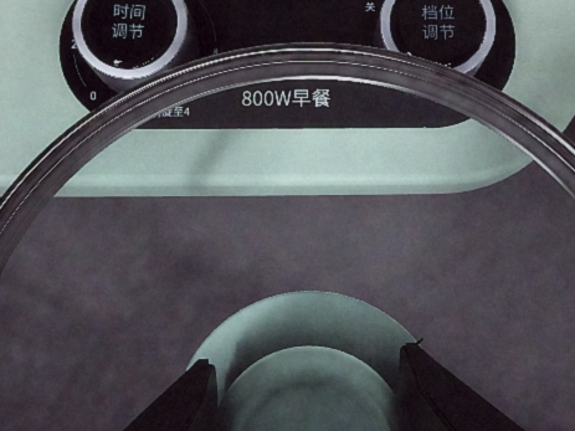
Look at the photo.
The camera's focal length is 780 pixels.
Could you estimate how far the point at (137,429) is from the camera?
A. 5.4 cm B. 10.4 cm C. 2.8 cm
B
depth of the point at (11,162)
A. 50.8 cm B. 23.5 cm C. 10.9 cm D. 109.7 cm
B
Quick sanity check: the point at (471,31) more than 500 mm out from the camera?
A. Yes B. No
B
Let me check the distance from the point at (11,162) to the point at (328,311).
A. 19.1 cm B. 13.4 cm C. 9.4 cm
B
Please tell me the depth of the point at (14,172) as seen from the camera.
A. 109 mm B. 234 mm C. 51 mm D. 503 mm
B
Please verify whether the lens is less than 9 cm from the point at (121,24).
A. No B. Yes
A
